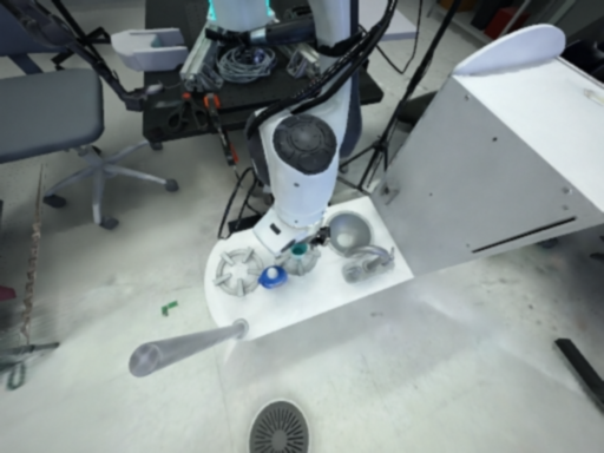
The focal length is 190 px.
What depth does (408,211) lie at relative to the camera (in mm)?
508

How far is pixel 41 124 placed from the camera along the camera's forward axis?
27.46 inches

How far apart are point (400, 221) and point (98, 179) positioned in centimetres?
145.0

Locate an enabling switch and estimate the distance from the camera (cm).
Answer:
[294, 32], 45.7 cm

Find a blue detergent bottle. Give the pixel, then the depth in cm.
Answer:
[281,275], 45.2 cm

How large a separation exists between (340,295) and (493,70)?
0.56m

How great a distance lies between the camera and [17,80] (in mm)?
793

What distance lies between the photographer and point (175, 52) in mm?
481

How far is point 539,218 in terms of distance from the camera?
269mm

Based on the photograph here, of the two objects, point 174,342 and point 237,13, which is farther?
point 237,13

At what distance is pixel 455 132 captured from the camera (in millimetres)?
341

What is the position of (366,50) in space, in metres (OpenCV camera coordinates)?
(0.070, -0.191, 0.204)

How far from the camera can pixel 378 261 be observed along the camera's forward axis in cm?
47.2

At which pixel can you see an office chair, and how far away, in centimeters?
(69,113), 72.8 centimeters

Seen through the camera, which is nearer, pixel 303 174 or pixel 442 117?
pixel 303 174

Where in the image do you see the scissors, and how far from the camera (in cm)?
(197,110), 43.1 cm

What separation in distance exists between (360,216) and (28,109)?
1.32 m

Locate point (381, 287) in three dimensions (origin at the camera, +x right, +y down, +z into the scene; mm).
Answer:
(230, 175, 544)

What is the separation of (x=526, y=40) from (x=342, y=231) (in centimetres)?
53.8

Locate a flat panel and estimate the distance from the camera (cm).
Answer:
[531,40], 31.3 cm

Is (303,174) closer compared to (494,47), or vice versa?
(303,174)

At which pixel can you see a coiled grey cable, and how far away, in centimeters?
(229,77), 47.2 centimeters

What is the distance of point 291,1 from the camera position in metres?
0.74
